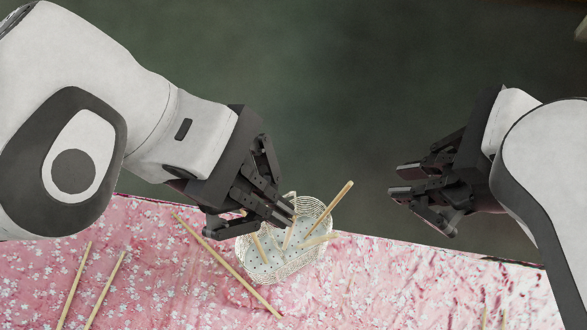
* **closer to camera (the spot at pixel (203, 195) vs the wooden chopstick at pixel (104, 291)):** spot at pixel (203, 195)
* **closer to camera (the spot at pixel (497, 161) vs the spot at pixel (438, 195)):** spot at pixel (497, 161)
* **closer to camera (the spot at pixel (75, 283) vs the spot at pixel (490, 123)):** spot at pixel (490, 123)
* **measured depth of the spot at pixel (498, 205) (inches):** 20.4
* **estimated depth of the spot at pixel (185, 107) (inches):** 18.6
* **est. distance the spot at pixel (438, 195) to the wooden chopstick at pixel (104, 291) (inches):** 23.6
